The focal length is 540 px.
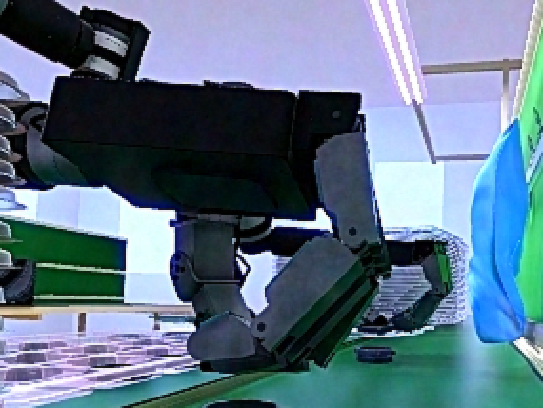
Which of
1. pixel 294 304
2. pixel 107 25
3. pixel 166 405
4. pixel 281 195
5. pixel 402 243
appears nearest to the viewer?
pixel 294 304

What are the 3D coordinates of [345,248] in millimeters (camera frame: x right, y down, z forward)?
(34, 20, 238)

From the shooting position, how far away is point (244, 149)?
10.18 inches

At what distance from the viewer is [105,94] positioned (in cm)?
28.4

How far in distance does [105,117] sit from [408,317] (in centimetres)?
57.8

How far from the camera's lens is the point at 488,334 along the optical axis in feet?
2.028

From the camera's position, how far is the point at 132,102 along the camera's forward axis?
11.01 inches

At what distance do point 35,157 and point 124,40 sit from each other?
92.9cm

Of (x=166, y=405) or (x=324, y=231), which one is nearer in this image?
(x=166, y=405)

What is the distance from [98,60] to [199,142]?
980 millimetres

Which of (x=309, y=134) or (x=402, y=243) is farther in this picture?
(x=402, y=243)

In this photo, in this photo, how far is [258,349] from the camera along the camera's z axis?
239 millimetres

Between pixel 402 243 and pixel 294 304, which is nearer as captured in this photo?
pixel 294 304

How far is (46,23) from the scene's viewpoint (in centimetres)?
108.3

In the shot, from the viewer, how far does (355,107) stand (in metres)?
0.260

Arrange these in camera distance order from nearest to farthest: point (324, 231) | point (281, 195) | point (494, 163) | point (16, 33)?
point (281, 195), point (494, 163), point (324, 231), point (16, 33)

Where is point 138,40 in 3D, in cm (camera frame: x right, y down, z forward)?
(-25.4, -31.8, 119.2)

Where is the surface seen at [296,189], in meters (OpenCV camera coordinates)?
(0.015, -0.007, 0.292)

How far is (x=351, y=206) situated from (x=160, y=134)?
9.6cm

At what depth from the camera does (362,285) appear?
0.865ft

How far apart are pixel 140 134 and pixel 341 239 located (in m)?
0.108

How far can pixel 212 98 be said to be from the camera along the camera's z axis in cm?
27.1

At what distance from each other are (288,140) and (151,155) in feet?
0.226
